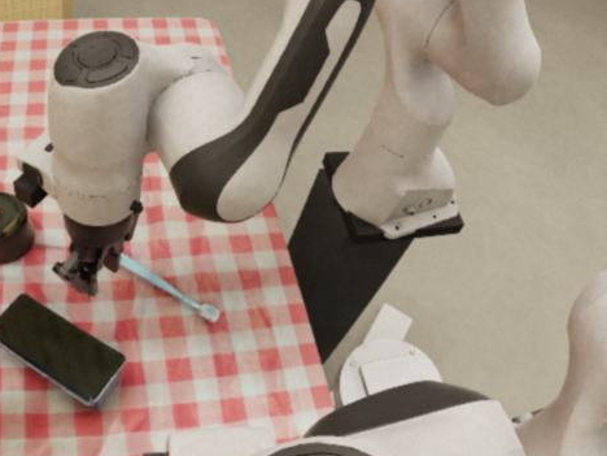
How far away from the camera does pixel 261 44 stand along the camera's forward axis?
2367mm

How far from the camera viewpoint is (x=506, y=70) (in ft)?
2.153

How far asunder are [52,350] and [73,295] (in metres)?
0.118

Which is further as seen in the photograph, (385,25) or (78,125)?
(385,25)

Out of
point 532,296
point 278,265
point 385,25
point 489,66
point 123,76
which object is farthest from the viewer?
point 532,296

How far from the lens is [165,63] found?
1.562 feet

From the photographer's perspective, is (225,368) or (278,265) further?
(278,265)

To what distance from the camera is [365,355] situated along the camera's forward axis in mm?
1075

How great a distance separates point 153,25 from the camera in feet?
3.721

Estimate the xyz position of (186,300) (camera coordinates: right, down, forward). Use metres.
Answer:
(-0.155, 0.099, 0.791)

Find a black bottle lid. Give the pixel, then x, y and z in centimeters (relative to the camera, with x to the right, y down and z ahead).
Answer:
(3, 231), at (-38.7, 1.2, 70.9)

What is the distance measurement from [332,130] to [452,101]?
1.370 m

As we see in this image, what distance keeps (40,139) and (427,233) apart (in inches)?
24.84

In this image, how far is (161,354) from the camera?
0.742m

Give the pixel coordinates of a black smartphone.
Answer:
[74, 354]

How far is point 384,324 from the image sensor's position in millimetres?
1701

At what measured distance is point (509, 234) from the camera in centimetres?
207.8

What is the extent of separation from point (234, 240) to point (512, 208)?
5.140 feet

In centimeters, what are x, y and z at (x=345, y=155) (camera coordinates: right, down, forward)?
(7.2, -12.2, 101.2)
